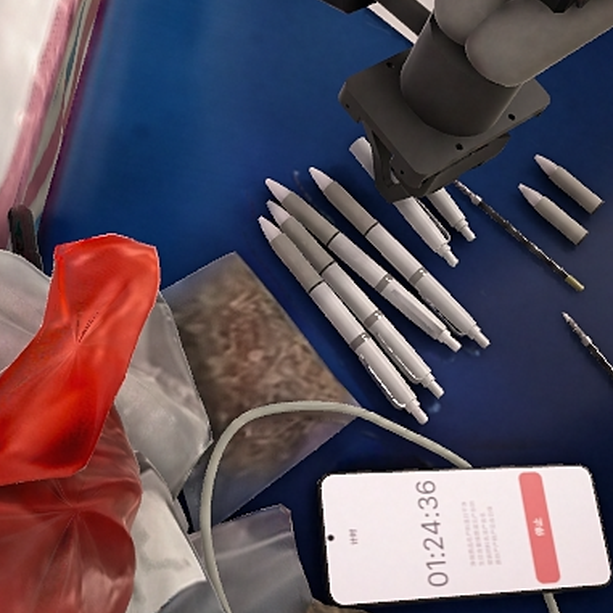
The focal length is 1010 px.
(1) The phone width?
a: 0.067 metres
b: 0.014 metres
c: 0.031 metres
Solution: a: 0.067 metres
(2) Tell me the distance from the viewpoint to the phone.
a: 2.529 metres
b: 1.155 metres
c: 0.528 metres
d: 0.241 metres
Solution: c: 0.528 metres
(3) Please determine how far apart the phone at x=469, y=525 and the white charging cable at x=335, y=407 are.
a: 0.179 metres
b: 0.093 metres
Solution: b: 0.093 metres
